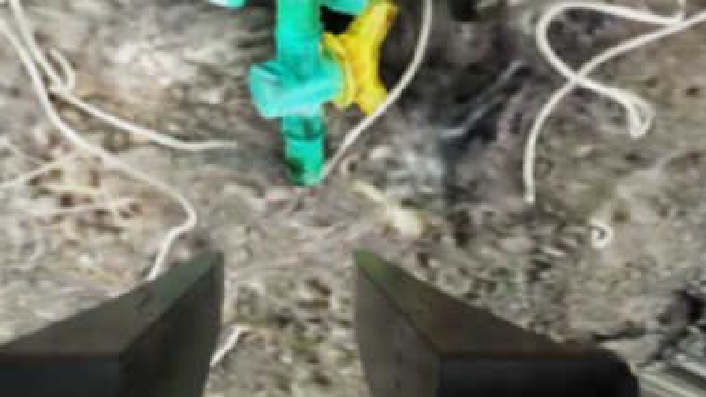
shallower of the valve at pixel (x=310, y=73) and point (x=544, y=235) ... valve at pixel (x=310, y=73)
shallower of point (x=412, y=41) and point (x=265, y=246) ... point (x=412, y=41)
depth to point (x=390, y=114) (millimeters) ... 328
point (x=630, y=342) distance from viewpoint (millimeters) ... 370
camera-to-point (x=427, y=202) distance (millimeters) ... 346
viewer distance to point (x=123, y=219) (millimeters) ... 340
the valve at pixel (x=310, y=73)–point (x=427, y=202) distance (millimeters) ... 95
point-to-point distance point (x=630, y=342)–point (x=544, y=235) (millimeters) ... 69
